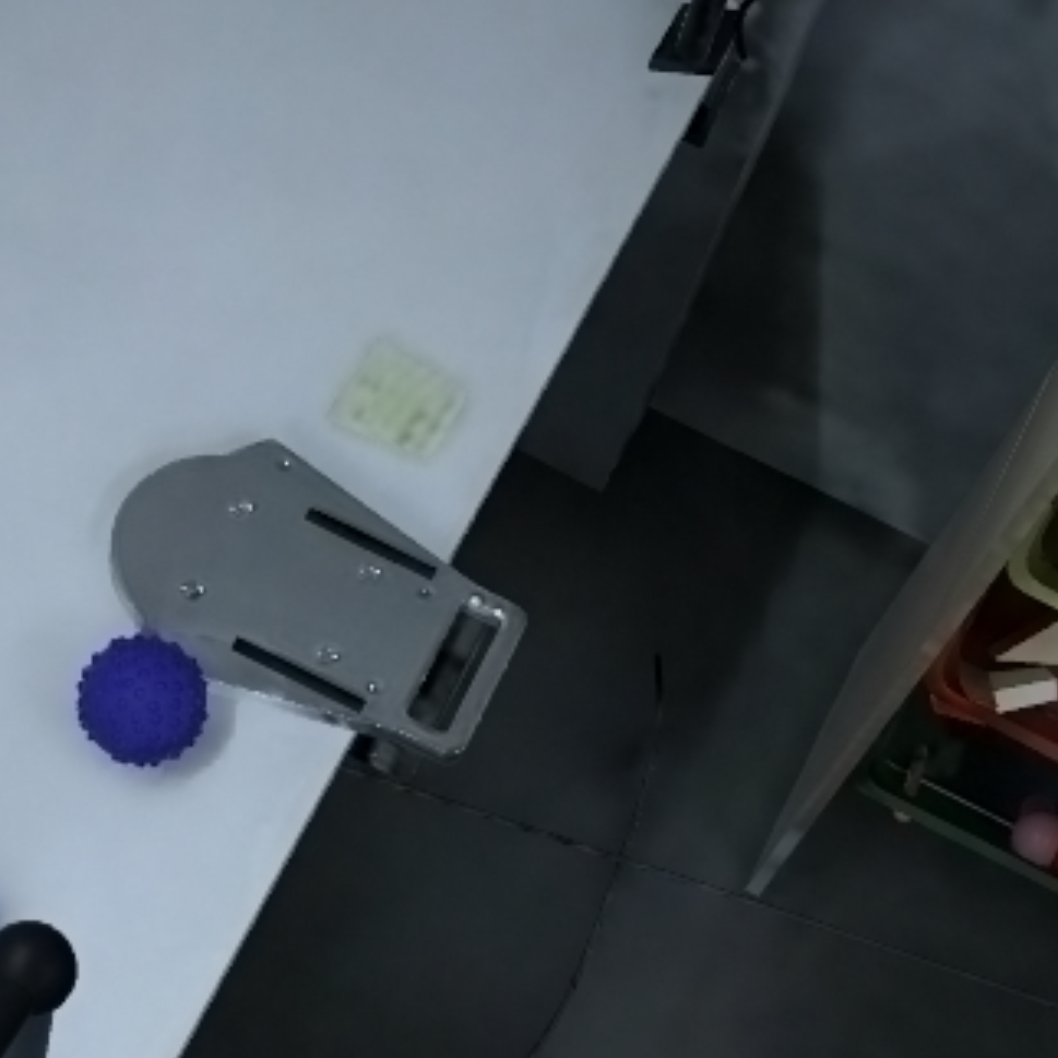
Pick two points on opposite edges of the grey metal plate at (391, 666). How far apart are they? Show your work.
True span: about 28.4 cm
Edge pixels: (131, 488), (476, 726)
Span in pixels = sqrt((476 - 131)^2 + (726 - 488)^2) = 419 px
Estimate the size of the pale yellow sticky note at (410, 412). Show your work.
True span: about 7.7 cm
Edge pixels: (351, 377), (445, 433)
Span in pixels = sqrt((445 - 351)^2 + (433 - 377)^2) = 109 px
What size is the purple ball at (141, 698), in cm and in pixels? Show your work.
True span: about 8.5 cm
Edge pixels: (92, 655), (192, 743)
Span in pixels = sqrt((192 - 92)^2 + (743 - 655)^2) = 133 px
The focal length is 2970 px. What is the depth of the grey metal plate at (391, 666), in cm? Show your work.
Distance = focal length * true span / span in pixels = 2970 * 28.4 / 419 = 201.3 cm
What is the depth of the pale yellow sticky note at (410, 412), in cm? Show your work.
Distance = focal length * true span / span in pixels = 2970 * 7.7 / 109 = 209.8 cm
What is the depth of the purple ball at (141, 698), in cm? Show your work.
Distance = focal length * true span / span in pixels = 2970 * 8.5 / 133 = 189.8 cm
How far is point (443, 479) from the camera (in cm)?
205.9
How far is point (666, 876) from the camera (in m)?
2.785
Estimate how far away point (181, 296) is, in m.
2.080
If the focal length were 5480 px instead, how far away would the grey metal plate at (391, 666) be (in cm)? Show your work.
Distance = focal length * true span / span in pixels = 5480 * 28.4 / 419 = 371.4 cm
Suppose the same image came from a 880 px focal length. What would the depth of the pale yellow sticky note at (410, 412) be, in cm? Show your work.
Distance = focal length * true span / span in pixels = 880 * 7.7 / 109 = 62.2 cm
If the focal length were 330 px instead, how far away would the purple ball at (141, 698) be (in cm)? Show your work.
Distance = focal length * true span / span in pixels = 330 * 8.5 / 133 = 21.1 cm
